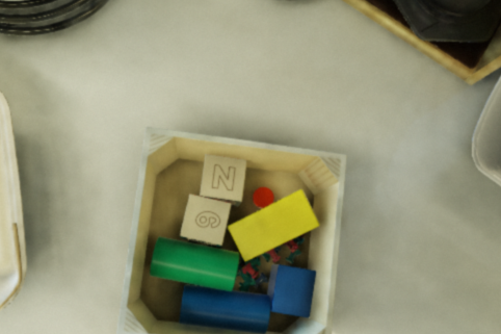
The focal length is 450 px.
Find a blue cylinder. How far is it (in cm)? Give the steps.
Position in the image: (244, 308)
Endpoints: (181, 303), (270, 314)
Span in pixels = √((270 - 181)² + (314 - 303)²) = 90 px
Actual span ≈ 6.0 cm
Depth = focal length · actual span / span in pixels = 450 · 6.0 / 90 = 30.0 cm
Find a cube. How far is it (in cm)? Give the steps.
Position in the image: (215, 177)
Endpoints: (201, 177), (244, 183)
Span in pixels = √((244 - 201)² + (183 - 177)²) = 43 px
Actual span ≈ 3.0 cm
Depth = focal length · actual span / span in pixels = 450 · 3.0 / 43 = 31.4 cm
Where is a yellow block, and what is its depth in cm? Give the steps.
Position in the image: (252, 232)
Endpoints: (236, 244), (311, 206)
Span in pixels = √((311 - 236)² + (244 - 206)²) = 84 px
Actual span ≈ 5.8 cm
Depth = focal length · actual span / span in pixels = 450 · 5.8 / 84 = 31.1 cm
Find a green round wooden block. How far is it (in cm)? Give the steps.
Position in the image: (202, 268)
Endpoints: (152, 255), (236, 272)
Span in pixels = √((236 - 152)² + (272 - 255)²) = 86 px
Actual span ≈ 5.6 cm
Depth = focal length · actual span / span in pixels = 450 · 5.6 / 86 = 29.3 cm
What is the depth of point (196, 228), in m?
0.306
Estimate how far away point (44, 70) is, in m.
0.340
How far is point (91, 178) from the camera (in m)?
0.335
